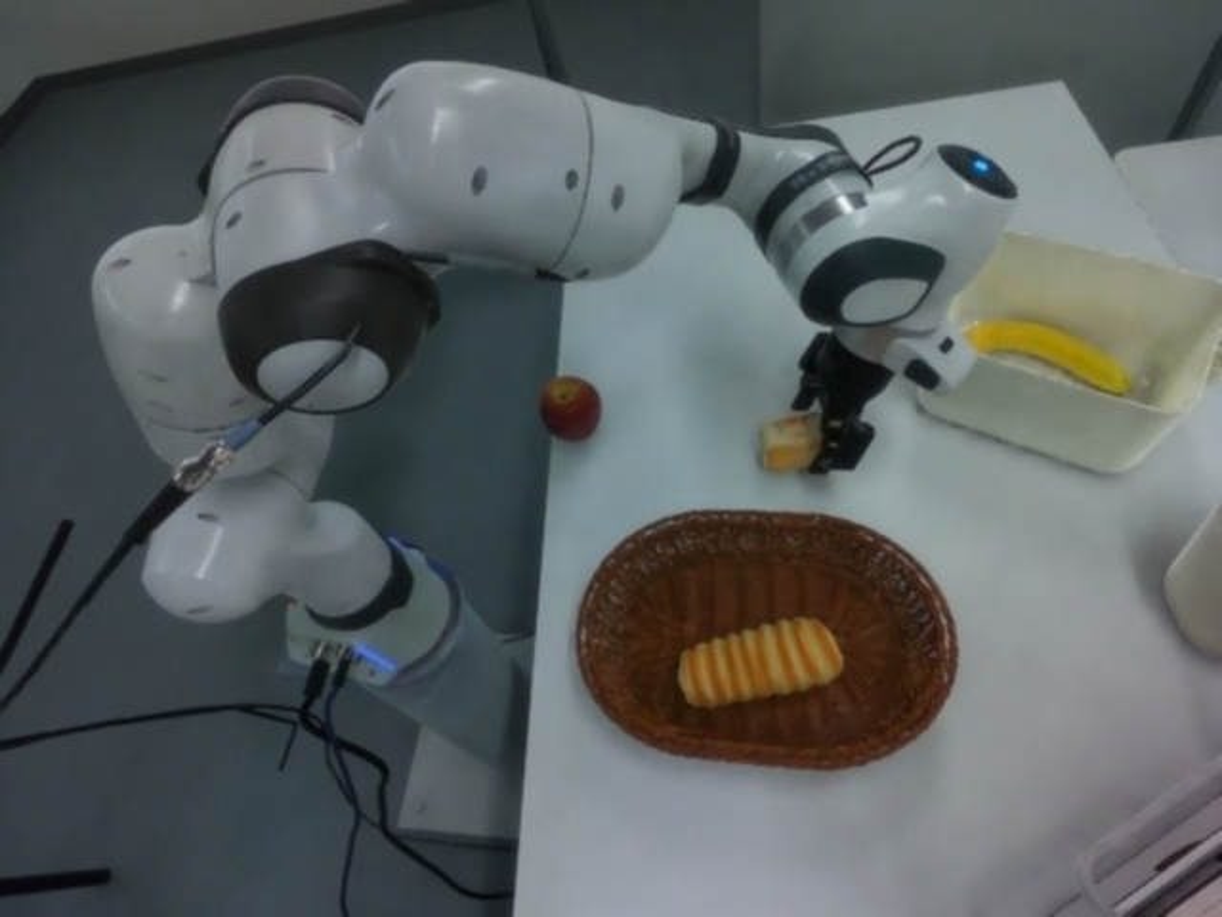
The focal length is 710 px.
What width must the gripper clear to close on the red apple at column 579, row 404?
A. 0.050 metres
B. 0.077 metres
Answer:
B
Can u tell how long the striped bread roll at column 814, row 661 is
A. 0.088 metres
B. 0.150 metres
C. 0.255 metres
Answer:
B
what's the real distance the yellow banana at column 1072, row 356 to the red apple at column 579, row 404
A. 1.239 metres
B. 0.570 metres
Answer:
B
